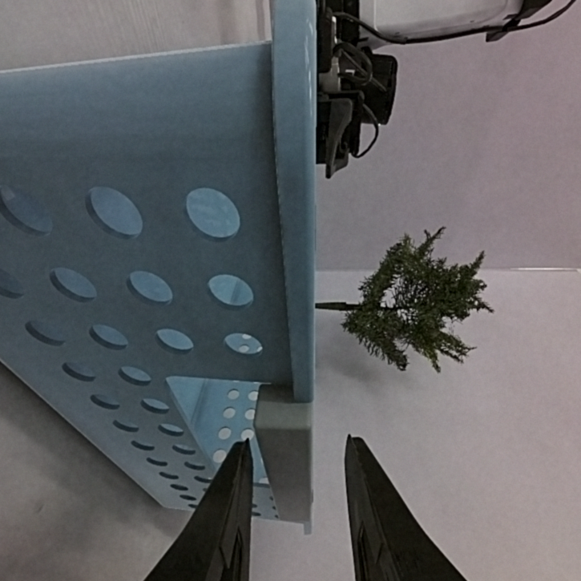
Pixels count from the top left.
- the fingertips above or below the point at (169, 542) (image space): Above.
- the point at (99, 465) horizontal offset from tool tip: Left by 0.080 m.
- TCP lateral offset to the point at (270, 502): Left by 0.013 m.
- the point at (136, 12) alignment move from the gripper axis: Left by 0.075 m, up by 0.140 m.
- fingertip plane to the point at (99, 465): 0.015 m.
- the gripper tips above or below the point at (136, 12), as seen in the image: Below.
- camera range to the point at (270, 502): 0.138 m.
